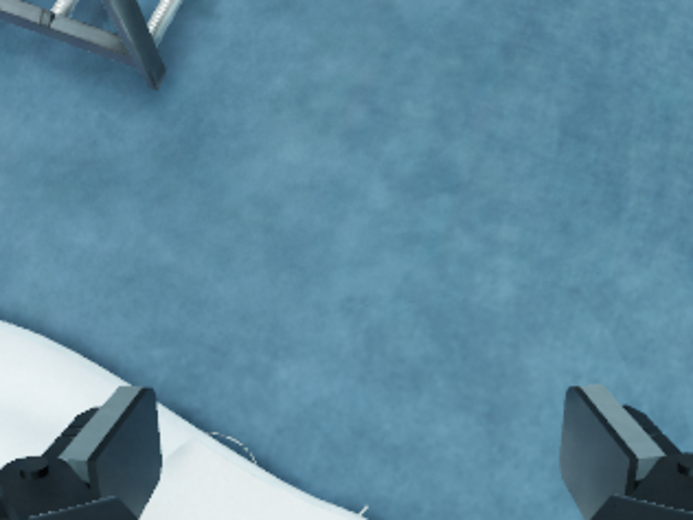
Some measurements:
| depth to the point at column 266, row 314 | 33.7 cm |
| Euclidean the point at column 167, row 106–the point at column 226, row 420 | 16.3 cm |
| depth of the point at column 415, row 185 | 34.9 cm |
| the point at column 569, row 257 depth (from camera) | 34.1 cm |
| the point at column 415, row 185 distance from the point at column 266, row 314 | 9.7 cm |
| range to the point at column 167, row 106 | 35.9 cm |
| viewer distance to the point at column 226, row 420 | 32.7 cm |
